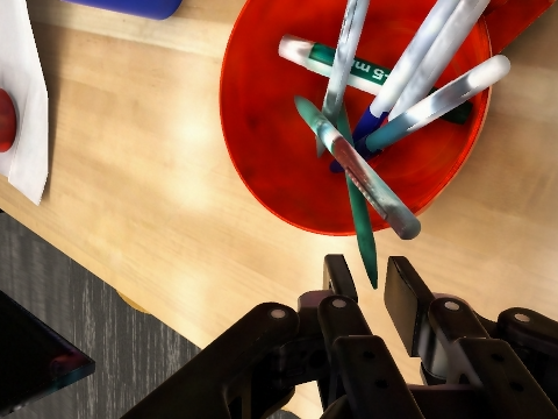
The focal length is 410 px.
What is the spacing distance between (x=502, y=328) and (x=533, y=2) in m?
0.160

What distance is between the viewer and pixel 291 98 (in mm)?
270

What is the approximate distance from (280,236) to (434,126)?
0.138 meters

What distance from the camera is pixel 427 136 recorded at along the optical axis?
0.245 metres

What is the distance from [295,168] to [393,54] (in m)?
0.092

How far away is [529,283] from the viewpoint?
0.225 metres

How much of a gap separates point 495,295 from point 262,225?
0.171m

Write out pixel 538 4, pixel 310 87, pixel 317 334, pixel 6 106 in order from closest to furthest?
pixel 317 334, pixel 538 4, pixel 310 87, pixel 6 106

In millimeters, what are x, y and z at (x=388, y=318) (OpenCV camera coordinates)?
(74, 73, 275)

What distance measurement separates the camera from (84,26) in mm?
432

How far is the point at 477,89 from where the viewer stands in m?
0.150

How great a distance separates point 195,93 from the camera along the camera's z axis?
35.3 centimetres

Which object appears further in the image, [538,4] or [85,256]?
[85,256]

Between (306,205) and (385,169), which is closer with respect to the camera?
(306,205)

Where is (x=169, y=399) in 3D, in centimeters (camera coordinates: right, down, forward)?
(-2.2, 3.8, 8.4)

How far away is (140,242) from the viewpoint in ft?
1.372

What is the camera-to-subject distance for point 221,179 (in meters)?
0.347
